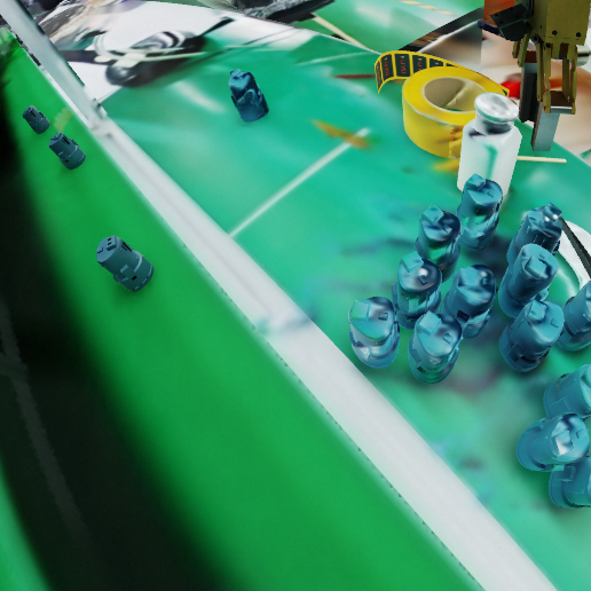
(1) Which lies at a shorter distance from the camera: point (550, 30) or the blue cylinder at (132, 262)? Tell me briefly.
Solution: point (550, 30)
(2) Please report the distance between the lens and the yellow tape roll at (439, 91). Tell me briefly.
Solution: 17.9 inches.
(3) Check whether the distance from the camera to point (418, 81) is below 10 inches.
Solution: No
